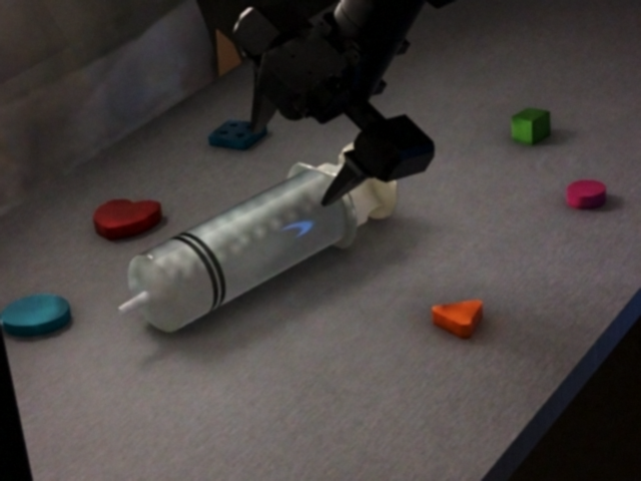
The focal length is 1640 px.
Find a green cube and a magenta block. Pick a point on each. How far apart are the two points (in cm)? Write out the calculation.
Green cube: at (534, 131), depth ≈ 158.5 cm
Magenta block: at (588, 196), depth ≈ 144.8 cm
Difference in the image plane ≈ 7.3 cm
Depth difference = 158.5 - 144.8 = 13.7 cm
Straight-line distance = √(difference in the image plane² + depth difference²) = √(7.3² + 13.7²) = 15.5 cm
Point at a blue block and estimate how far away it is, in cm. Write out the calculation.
Location: (239, 132)
Opposite edges: (212, 131), (261, 138)
Apparent span = √((261 - 212)² + (138 - 131)²) = 49 px
Real span ≈ 5.1 cm
Depth = focal length × real span / apparent span = 1640 × 5.1 / 49 = 170.7 cm
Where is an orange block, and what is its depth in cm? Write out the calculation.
Location: (461, 321)
Opposite edges: (432, 323), (481, 319)
Apparent span = √((481 - 432)² + (323 - 319)²) = 49 px
Real span ≈ 3.9 cm
Depth = focal length × real span / apparent span = 1640 × 3.9 / 49 = 130.5 cm
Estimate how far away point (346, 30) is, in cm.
123.8
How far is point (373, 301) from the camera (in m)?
1.342
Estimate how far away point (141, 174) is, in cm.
161.5
